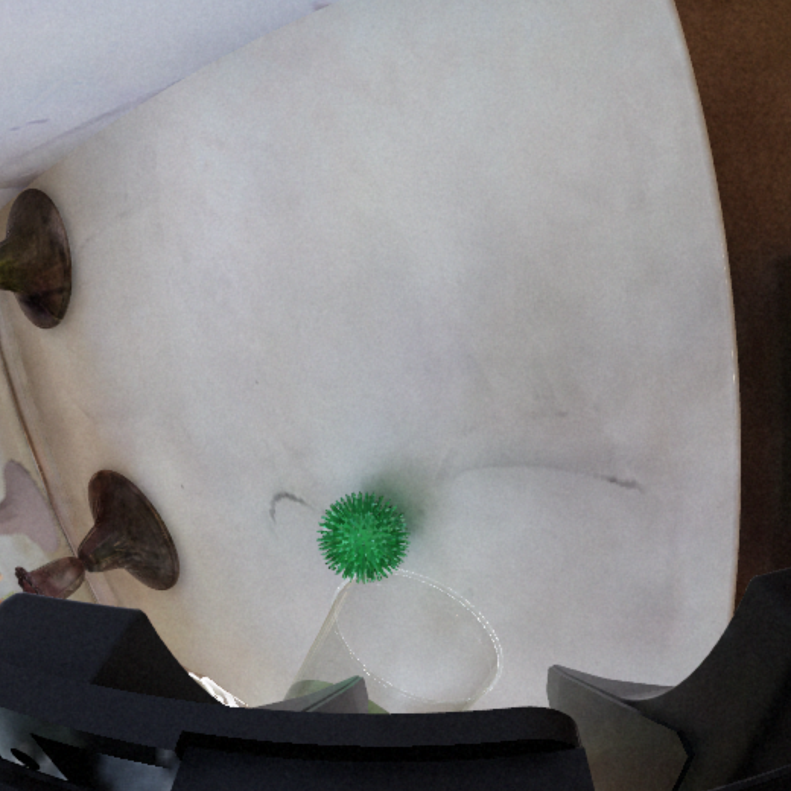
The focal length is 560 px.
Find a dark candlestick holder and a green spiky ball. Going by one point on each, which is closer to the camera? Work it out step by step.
Dark candlestick holder: pixel (149, 554), depth ≈ 31.6 cm
Green spiky ball: pixel (359, 528), depth ≈ 21.6 cm
Depths: 21.6 < 31.6
Answer: green spiky ball
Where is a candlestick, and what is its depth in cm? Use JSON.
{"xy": [43, 285], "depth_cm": 28.7}
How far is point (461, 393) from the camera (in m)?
0.210
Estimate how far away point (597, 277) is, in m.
0.179
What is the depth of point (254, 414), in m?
0.256
